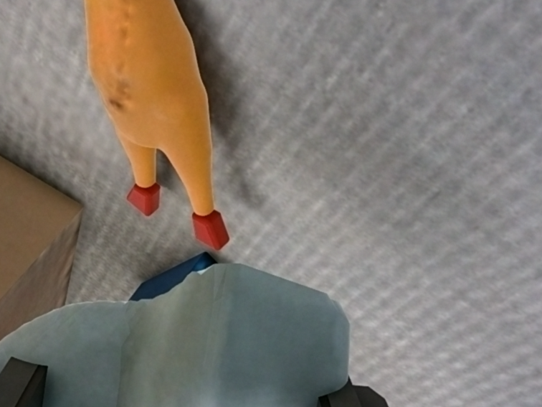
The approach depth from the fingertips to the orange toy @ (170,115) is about 16.9 centimetres.
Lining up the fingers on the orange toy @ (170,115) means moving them 1.0 centimetres to the left and 3.7 centimetres up.
